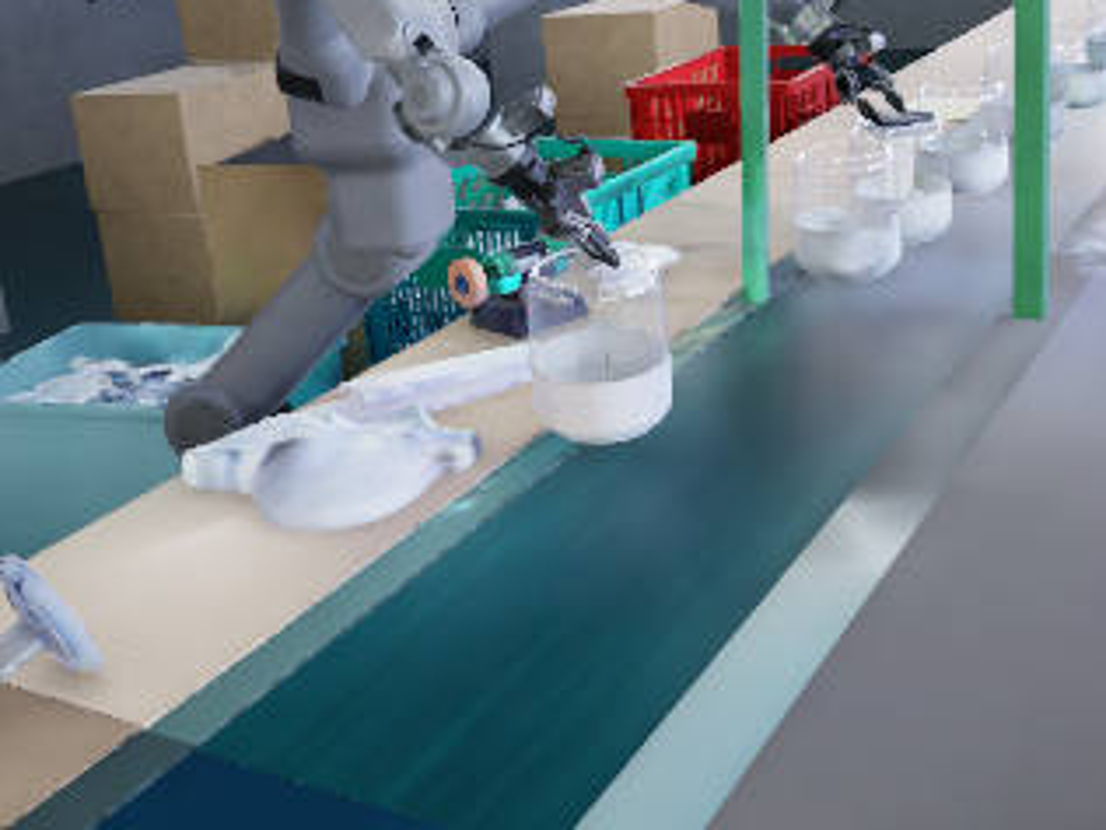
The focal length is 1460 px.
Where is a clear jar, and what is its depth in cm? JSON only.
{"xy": [617, 358], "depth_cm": 164.9}
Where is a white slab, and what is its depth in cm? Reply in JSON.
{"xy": [407, 376], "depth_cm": 201.1}
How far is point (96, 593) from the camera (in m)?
1.519
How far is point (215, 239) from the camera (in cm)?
342.1
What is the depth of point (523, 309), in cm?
219.3
